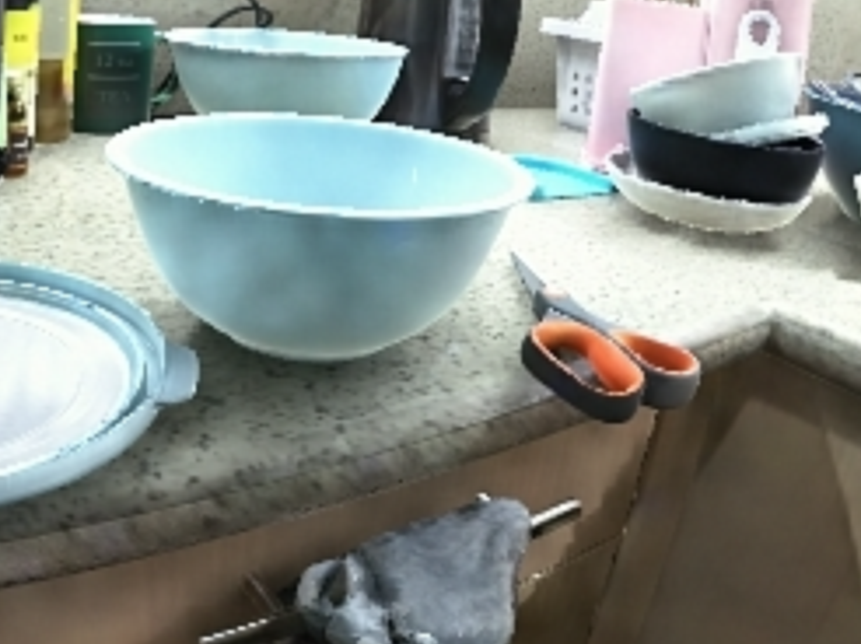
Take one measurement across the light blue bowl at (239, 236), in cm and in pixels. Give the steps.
Actual size ≈ 13.8 cm
Opposite edges: (143, 238), (497, 238)
Apparent size = 497 − 143 = 354 px
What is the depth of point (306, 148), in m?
0.45
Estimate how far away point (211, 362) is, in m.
0.34
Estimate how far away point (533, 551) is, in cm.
44.8
